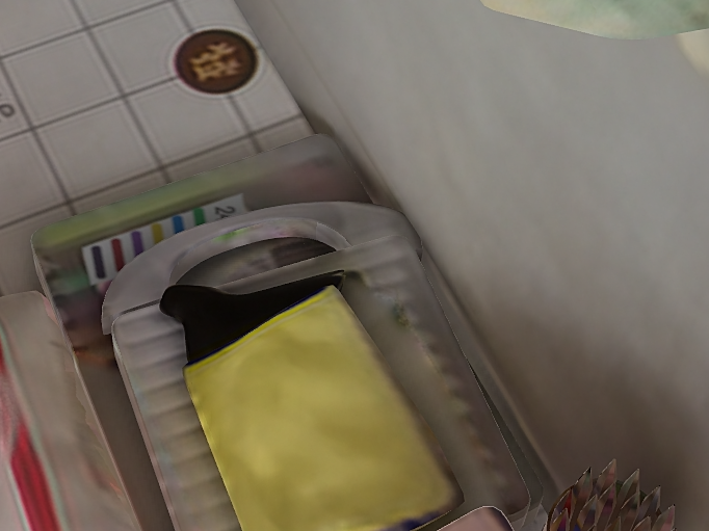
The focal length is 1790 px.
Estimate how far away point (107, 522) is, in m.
0.698
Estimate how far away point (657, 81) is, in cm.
56.2
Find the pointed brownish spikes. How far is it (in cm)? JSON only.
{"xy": [587, 513], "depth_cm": 62.4}
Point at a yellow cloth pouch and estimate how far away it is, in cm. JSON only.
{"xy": [364, 460], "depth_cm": 73.6}
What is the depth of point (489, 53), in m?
0.674
